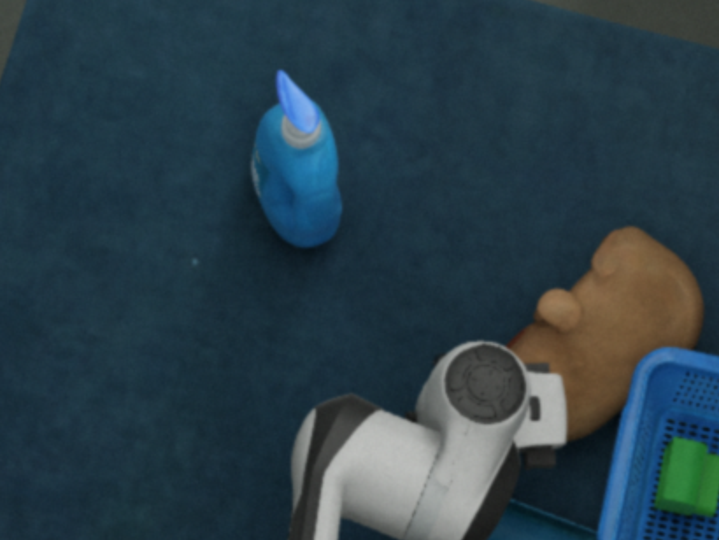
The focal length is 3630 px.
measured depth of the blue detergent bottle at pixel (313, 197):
3.46 m
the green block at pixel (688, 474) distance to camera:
3.53 m
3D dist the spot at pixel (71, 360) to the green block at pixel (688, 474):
0.62 m
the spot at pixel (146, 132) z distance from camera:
3.64 m
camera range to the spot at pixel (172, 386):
3.59 m
